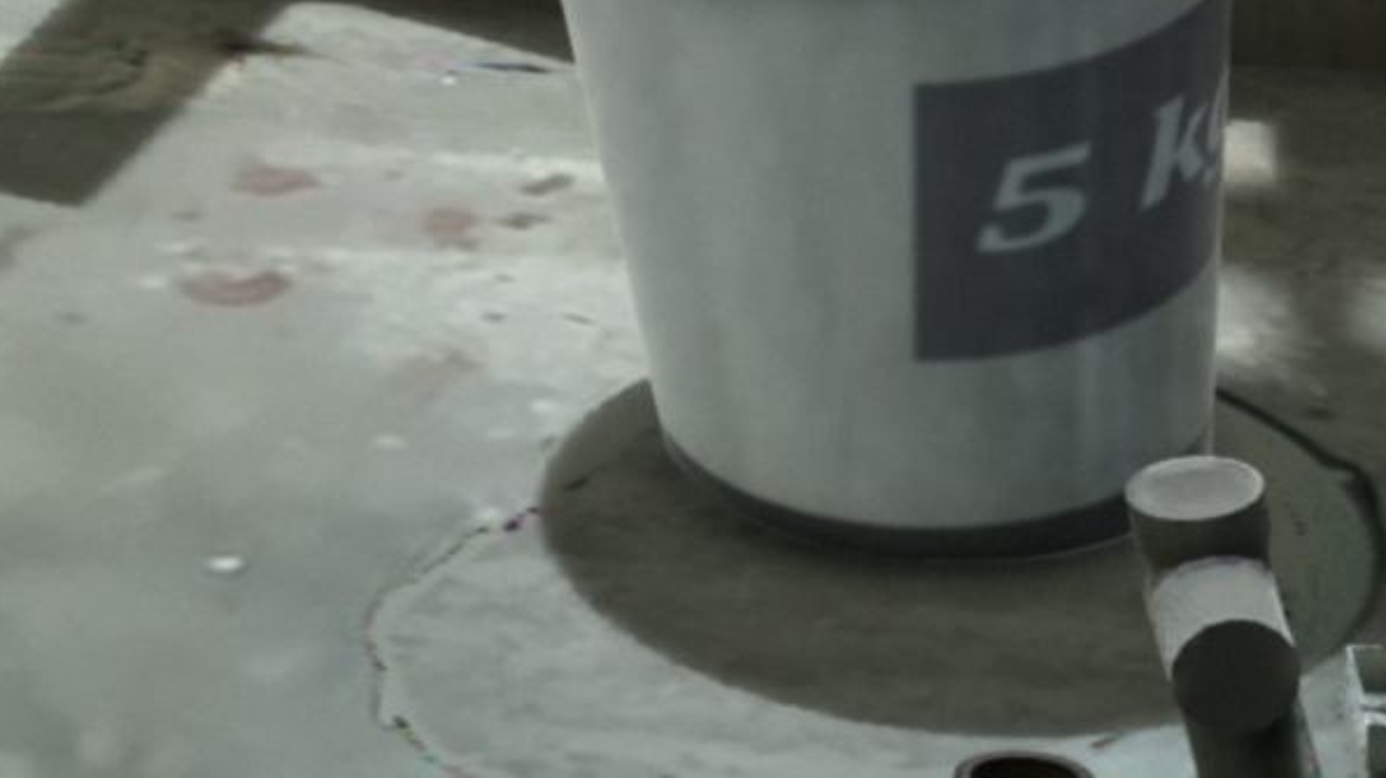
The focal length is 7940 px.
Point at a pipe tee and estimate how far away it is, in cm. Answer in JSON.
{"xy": [1252, 718], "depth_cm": 164.0}
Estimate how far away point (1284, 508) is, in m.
1.835
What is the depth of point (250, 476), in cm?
183.6
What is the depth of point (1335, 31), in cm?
206.0
